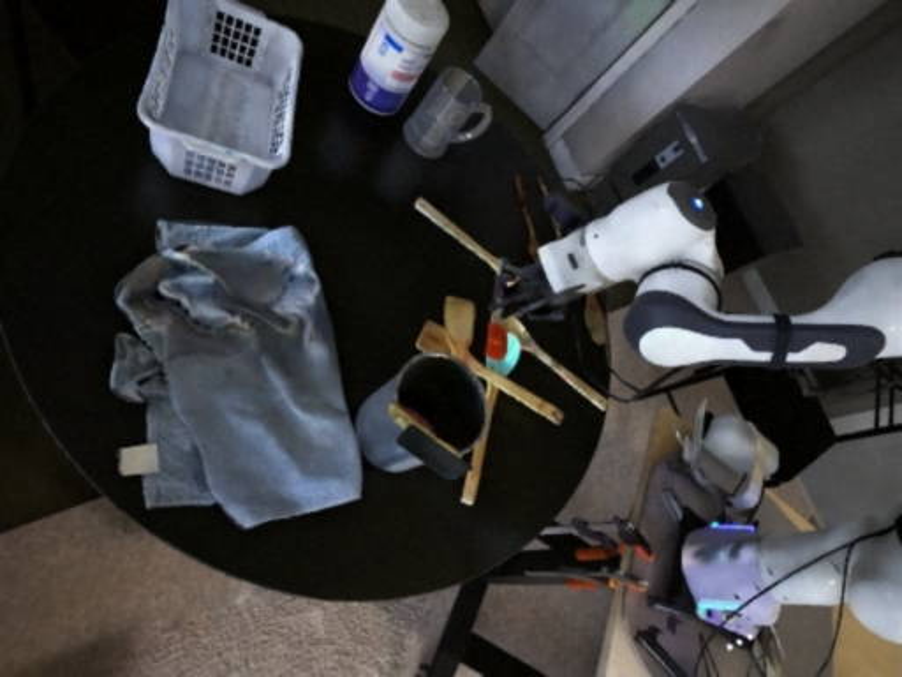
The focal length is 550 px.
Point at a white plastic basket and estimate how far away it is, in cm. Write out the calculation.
Location: (219, 92)
Edges: (198, 182), (249, 7)
Span in the image = sqrt((249 - 198)^2 + (182 - 7)^2) = 182 px
Physical span ≈ 28.7 cm
Distance from the camera = focal length * physical span / span in the image = 550 * 28.7 / 182 = 86.7 cm
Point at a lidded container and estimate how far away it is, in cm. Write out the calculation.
Location: (381, 59)
Edges: (363, 48), (415, 81)
Span in the image = sqrt((415 - 363)^2 + (81 - 48)^2) = 62 px
Physical span ≈ 10.8 cm
Distance from the camera = focal length * physical span / span in the image = 550 * 10.8 / 62 = 95.8 cm
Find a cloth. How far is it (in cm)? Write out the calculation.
Location: (222, 438)
Edges: (187, 220), (253, 526)
Span in the image = sqrt((253 - 187)^2 + (526 - 220)^2) = 313 px
Physical span ≈ 44.2 cm
Distance from the camera = focal length * physical span / span in the image = 550 * 44.2 / 313 = 77.7 cm
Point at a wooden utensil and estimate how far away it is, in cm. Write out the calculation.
Location: (513, 390)
Edges: (465, 357), (561, 420)
Span in the image = sqrt((561 - 465)^2 + (420 - 357)^2) = 115 px
Physical span ≈ 20.9 cm
Distance from the camera = focal length * physical span / span in the image = 550 * 20.9 / 115 = 100.0 cm
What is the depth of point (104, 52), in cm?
83.4
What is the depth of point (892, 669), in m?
1.33
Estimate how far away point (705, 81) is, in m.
2.06
